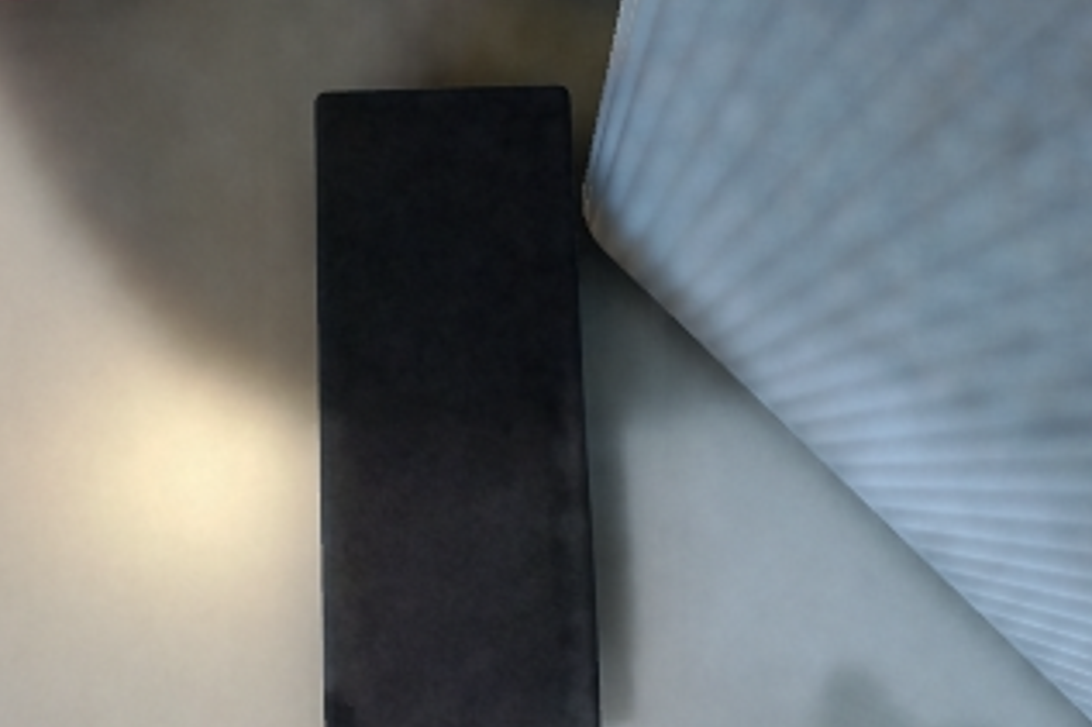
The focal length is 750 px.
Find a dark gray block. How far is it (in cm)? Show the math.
Location: (459, 260)
Endpoints: (320, 428), (585, 421)
Size in pixels = sqrt((585 - 320)^2 + (428 - 421)^2) = 265 px
Actual size ≈ 4.8 cm
Depth = focal length * actual size / size in pixels = 750 * 4.8 / 265 = 13.6 cm
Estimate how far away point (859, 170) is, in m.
0.083
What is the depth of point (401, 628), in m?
0.134
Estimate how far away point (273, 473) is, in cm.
16.6
